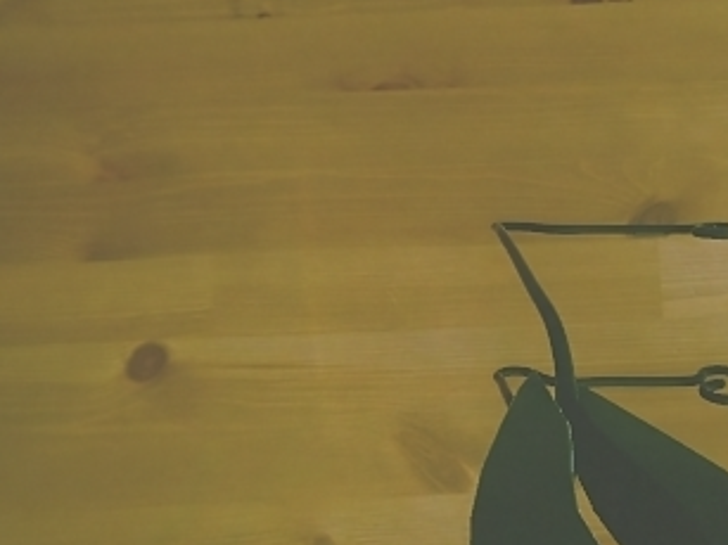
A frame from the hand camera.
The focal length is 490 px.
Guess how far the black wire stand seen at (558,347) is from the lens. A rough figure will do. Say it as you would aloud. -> Five inches
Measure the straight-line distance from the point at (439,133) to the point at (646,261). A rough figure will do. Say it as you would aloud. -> Six inches
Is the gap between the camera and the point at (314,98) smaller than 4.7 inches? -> Nope
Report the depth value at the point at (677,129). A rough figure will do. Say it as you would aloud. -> Ten inches
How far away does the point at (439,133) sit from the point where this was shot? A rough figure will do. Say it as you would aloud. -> Eleven inches
